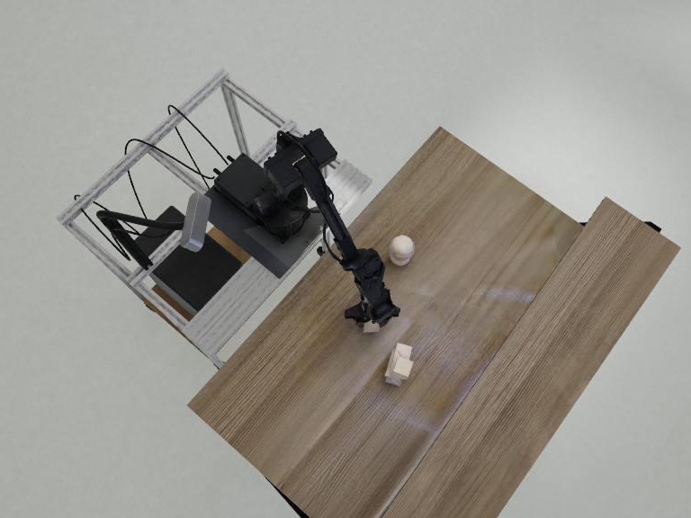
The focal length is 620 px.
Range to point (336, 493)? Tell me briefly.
The estimated depth of point (336, 493) from the camera is 112.0cm.
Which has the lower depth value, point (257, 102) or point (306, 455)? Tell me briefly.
Of point (306, 455) and point (257, 102), the one nearer the lens is point (306, 455).
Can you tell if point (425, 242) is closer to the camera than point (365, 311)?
No.
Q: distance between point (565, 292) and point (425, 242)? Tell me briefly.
Point (565, 292) and point (425, 242) are 30.7cm apart.
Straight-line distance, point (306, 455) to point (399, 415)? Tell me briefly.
Between point (306, 455) and point (399, 415), the distance is 18.7cm.
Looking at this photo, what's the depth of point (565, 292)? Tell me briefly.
Looking through the camera, point (565, 292) is about 111.5cm away.
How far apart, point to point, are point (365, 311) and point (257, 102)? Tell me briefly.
Measured in 3D, the distance from point (365, 311) to point (257, 102) is 63.0cm.
